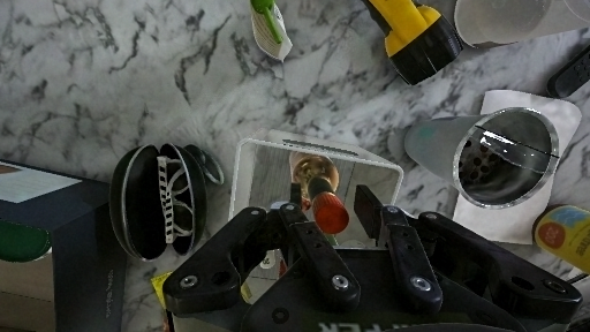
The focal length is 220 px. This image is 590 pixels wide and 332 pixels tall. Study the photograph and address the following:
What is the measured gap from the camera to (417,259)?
0.080 m

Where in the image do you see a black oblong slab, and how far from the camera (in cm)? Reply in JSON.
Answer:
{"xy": [558, 84], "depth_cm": 29.9}

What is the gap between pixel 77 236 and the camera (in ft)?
0.806

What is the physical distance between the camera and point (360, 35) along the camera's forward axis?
0.943 feet

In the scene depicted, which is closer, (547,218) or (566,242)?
(566,242)

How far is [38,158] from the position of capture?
0.312m

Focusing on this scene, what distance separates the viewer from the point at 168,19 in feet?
0.900

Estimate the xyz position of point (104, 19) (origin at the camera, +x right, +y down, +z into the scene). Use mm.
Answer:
(-231, -178, 272)

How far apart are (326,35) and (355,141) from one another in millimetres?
144

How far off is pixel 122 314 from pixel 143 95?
37.3 cm

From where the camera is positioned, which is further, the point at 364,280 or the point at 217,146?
the point at 217,146

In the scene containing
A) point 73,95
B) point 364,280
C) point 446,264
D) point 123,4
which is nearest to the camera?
point 364,280

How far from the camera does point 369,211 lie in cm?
14.0

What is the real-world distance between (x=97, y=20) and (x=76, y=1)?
27 mm

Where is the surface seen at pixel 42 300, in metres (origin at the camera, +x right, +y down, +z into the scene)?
(-0.417, 0.221, 0.369)

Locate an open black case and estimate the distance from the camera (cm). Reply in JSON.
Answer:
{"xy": [135, 188], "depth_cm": 30.2}

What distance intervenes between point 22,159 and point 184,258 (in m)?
0.261

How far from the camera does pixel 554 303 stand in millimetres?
71

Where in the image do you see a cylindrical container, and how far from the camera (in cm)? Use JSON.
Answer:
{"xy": [508, 130], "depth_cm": 20.2}

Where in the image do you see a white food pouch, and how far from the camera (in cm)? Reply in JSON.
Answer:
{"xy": [263, 32], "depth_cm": 22.1}

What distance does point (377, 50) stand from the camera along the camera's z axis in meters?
0.293
